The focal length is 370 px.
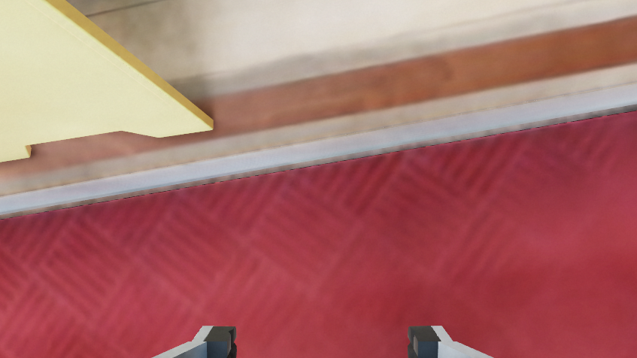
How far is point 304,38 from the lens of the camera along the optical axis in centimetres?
42.2

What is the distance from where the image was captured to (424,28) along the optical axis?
1.336 ft

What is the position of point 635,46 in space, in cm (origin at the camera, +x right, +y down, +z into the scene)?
(32.2, -13.5, 38.1)

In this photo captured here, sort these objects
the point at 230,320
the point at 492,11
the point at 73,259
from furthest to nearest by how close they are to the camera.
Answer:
the point at 73,259 > the point at 230,320 > the point at 492,11

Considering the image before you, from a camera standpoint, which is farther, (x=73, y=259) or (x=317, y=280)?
(x=73, y=259)

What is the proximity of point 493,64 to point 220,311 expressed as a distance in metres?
0.485

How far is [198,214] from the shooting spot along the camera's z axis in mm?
569

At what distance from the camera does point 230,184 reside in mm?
567

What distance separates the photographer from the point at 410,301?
0.524 m

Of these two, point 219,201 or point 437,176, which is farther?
point 219,201

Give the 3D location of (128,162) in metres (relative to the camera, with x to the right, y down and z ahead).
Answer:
(-0.221, -0.019, 0.437)

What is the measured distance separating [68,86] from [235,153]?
165 mm

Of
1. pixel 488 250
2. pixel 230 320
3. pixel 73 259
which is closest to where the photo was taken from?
pixel 488 250

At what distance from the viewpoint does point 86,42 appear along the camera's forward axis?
10.30 inches

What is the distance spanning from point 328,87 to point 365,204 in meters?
0.195

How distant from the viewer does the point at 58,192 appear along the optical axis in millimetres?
481

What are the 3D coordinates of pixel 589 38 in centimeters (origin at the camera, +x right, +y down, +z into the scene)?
(27.9, -14.4, 38.7)

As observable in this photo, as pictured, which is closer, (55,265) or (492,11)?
(492,11)

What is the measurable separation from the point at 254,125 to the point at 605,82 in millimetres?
369

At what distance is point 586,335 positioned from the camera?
0.494m

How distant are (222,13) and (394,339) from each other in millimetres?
478

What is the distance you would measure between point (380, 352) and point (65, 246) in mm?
509

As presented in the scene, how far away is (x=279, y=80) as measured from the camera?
0.422m
